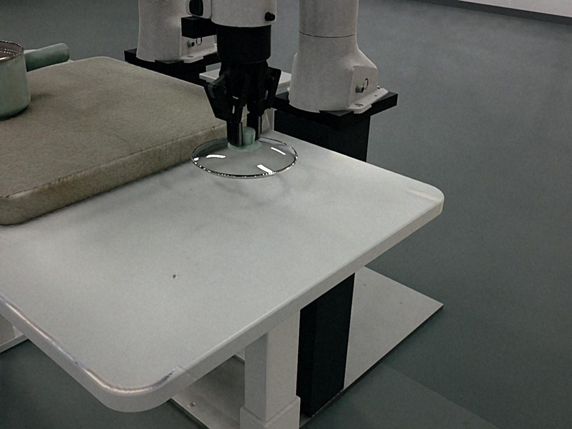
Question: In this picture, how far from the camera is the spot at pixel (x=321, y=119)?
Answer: 119.5 centimeters

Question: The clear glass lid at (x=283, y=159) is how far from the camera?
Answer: 90.8 centimeters

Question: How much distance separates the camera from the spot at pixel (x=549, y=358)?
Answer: 179.0 centimeters

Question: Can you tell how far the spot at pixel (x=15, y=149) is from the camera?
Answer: 92.3 centimeters

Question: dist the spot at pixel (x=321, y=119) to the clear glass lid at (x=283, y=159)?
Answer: 31.4 centimeters

